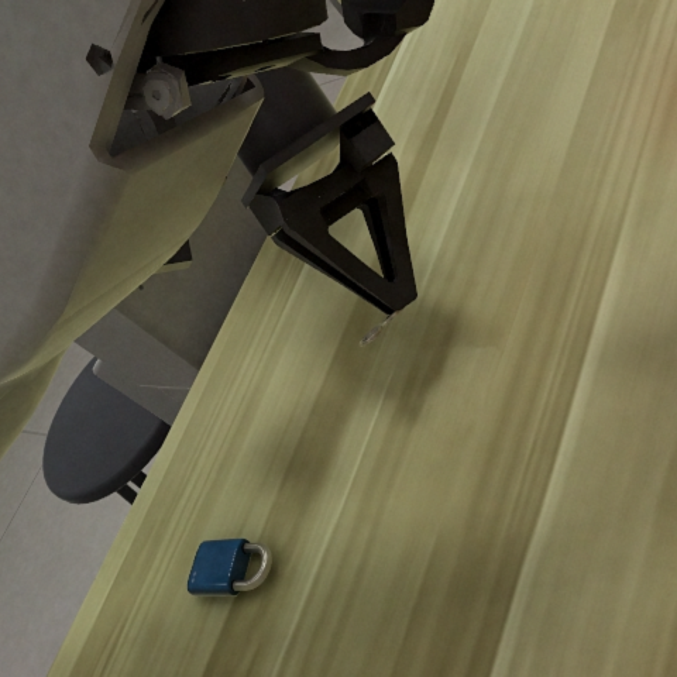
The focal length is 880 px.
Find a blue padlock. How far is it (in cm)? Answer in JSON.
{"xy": [216, 576], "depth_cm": 52.1}
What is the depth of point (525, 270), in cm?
51.7
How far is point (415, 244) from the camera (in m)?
0.60
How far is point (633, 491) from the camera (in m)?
0.39
